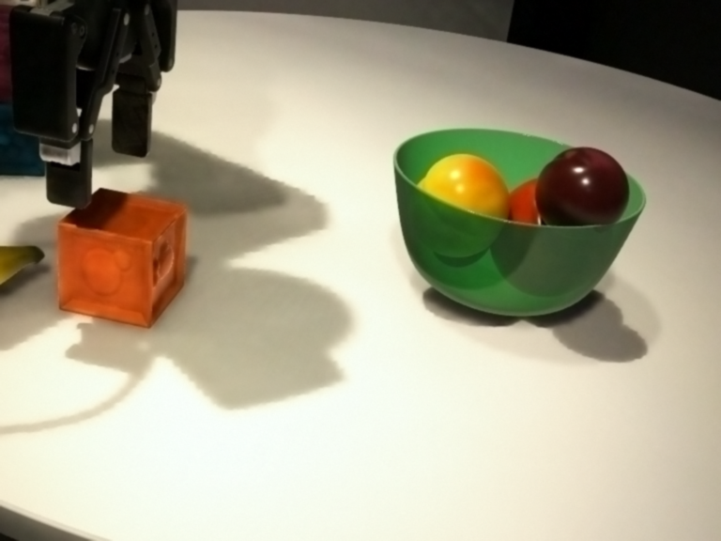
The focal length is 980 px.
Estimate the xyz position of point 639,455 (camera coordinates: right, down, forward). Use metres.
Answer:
(0.140, 0.093, 0.490)

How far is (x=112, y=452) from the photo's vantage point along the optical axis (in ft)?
1.45

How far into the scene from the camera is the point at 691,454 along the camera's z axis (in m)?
0.50

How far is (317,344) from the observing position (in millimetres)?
545

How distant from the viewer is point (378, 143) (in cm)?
85.4

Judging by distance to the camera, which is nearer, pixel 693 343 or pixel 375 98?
pixel 693 343

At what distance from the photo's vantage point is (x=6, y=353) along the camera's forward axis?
1.637ft

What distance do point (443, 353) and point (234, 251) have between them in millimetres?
163

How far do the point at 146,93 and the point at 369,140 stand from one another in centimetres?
33.3

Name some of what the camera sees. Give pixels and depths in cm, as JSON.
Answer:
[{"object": "dark red plum", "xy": [559, 196], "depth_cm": 53.0}, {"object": "orange block", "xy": [130, 276], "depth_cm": 52.8}]

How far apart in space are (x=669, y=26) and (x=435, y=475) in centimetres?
135.4

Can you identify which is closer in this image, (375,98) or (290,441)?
(290,441)

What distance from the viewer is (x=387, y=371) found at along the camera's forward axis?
53.0cm

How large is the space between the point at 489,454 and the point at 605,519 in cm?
6.3

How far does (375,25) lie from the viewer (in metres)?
1.25

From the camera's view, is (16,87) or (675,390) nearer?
(16,87)

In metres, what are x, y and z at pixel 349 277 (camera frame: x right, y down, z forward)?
(-0.007, 0.004, 0.622)

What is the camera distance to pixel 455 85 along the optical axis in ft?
3.44
